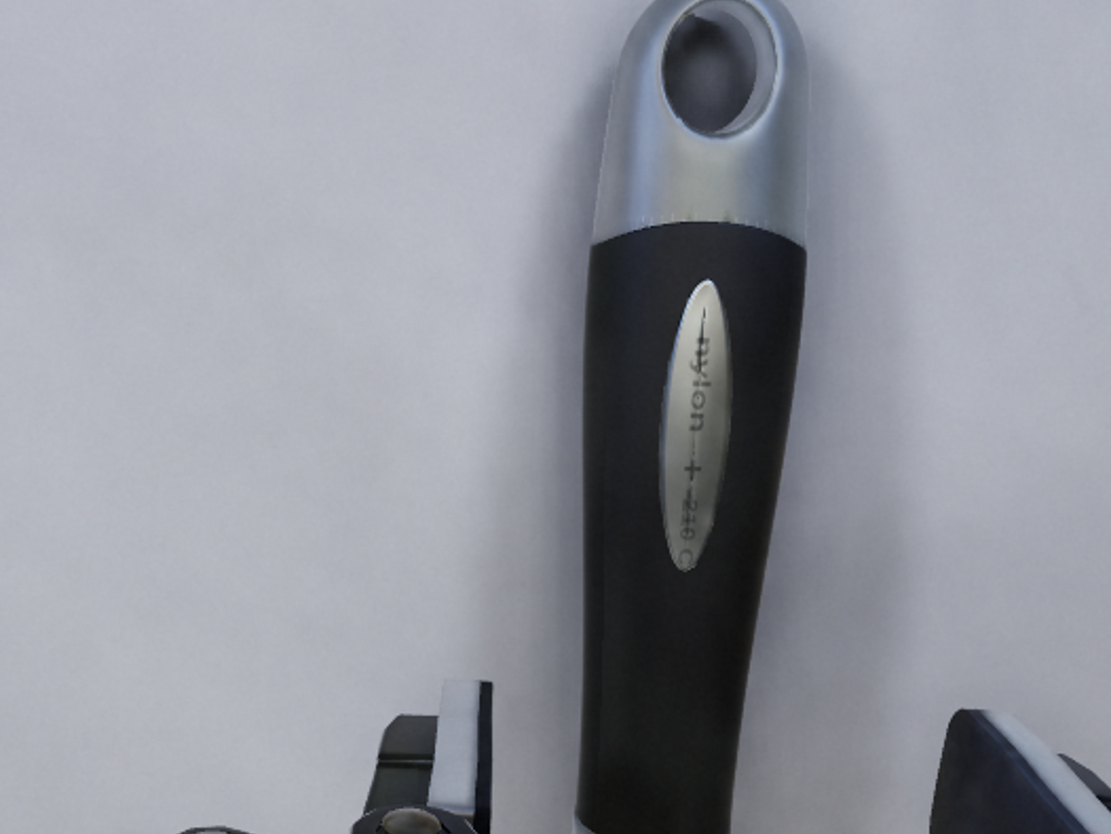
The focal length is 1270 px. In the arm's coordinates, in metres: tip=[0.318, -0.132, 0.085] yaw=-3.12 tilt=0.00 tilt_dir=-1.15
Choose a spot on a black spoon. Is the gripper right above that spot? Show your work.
Black spoon: at (725, 298)
Spot straight below the gripper: (691, 720)
Error right in the picture: about -0.001 m
Error up in the picture: about 0.058 m
Picture right, in the arm's axes = (cos(yaw), sin(yaw)) = (cos(-3.12), sin(-3.12)) = (-1.000, -0.022)
Picture up, in the arm's axes = (-sin(yaw), cos(yaw)) = (0.022, -1.000)
Move = error right * picture right + error up * picture up = -0.001 * (-1.000, -0.022) + 0.058 * (0.022, -1.000) = (0.002, -0.058) m
Goal = tip + move = (0.318, -0.132) + (0.002, -0.058) = (0.320, -0.190) m
Distance to move = sqrt(0.002^2 + (-0.058)^2) = 0.058 m
Lined up (within 0.02 m)? 0.058 >= 0.02, so no
